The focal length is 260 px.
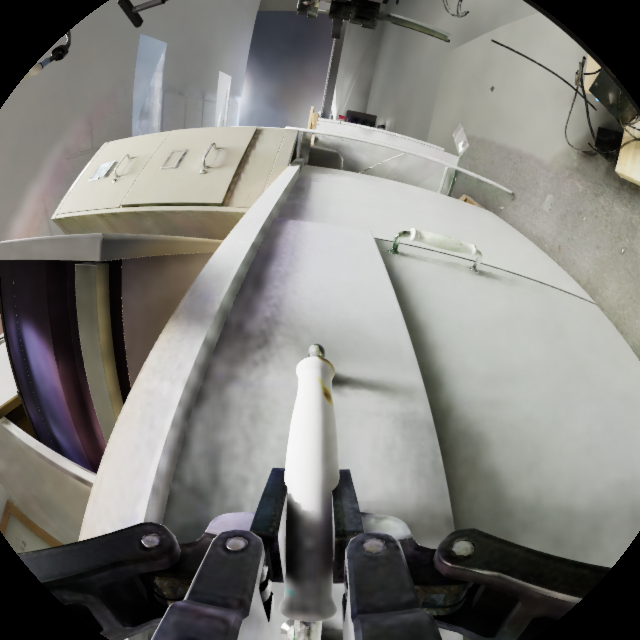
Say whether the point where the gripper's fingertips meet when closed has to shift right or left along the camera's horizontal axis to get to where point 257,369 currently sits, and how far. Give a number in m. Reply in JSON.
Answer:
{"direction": "left", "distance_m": 0.031}

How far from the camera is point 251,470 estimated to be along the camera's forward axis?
0.10 m

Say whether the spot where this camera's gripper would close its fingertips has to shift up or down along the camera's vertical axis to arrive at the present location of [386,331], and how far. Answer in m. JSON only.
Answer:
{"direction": "up", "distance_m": 0.056}

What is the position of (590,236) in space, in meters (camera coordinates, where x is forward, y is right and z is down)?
(0.460, 0.806, -0.249)

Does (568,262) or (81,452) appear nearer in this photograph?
(81,452)

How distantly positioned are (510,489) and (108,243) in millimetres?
283

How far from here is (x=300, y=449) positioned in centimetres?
7.8

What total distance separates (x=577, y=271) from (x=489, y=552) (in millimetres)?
922

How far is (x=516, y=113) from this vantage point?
67.4 cm

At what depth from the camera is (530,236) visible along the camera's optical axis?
2.415 feet

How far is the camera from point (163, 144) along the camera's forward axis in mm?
591

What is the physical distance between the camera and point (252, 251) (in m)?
0.23

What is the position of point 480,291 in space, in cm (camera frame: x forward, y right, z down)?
(28.1, 19.6, -3.5)

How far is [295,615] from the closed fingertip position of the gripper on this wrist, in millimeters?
48

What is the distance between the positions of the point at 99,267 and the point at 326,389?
6.98 inches

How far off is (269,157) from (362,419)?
703 mm

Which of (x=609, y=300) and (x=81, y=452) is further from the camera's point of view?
(x=609, y=300)

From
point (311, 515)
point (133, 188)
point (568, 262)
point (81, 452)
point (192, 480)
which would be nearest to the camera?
point (311, 515)

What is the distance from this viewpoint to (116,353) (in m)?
0.17

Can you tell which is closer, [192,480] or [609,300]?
[192,480]

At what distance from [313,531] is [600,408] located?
0.32m

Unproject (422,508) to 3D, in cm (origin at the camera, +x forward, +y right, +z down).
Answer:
(9.2, 4.7, 8.6)

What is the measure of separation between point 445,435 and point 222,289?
0.560 feet

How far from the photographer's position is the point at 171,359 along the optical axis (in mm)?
121

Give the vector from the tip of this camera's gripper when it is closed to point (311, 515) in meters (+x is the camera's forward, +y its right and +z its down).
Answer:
(-0.023, 0.001, -0.008)

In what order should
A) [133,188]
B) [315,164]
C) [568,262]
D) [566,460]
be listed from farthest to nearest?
[315,164] → [568,262] → [133,188] → [566,460]

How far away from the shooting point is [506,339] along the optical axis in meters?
0.22
